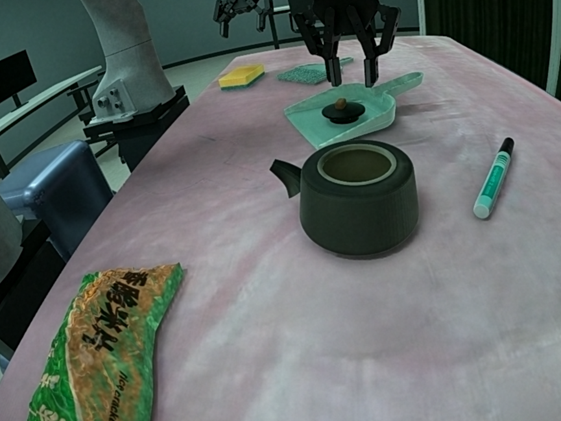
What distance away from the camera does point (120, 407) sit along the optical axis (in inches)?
5.73

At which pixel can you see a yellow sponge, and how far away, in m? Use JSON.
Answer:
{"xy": [239, 78], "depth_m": 0.634}

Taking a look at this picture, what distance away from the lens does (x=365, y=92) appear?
1.484 ft

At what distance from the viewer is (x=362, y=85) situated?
0.451 meters

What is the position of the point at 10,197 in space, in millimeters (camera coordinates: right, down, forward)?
(-467, -17, 420)

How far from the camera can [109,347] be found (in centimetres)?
16.9

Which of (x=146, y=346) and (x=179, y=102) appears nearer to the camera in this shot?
(x=146, y=346)

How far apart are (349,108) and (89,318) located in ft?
1.248

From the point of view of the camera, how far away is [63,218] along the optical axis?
1.574ft

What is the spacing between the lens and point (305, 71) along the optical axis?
2.103 feet

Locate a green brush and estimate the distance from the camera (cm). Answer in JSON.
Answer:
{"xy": [305, 72], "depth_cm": 63.3}

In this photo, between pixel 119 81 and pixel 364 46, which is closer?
pixel 364 46

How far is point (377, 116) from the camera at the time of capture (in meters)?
0.363

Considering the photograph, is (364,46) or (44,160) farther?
(44,160)

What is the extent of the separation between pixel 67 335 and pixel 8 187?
467mm

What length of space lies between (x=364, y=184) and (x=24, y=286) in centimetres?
37.9

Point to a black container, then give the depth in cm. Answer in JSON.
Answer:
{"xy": [336, 207], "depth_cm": 21.1}

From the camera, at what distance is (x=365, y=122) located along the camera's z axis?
0.364 meters

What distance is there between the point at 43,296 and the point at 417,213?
1.374ft

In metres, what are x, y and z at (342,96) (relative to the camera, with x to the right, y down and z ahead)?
(0.097, -0.179, 0.476)
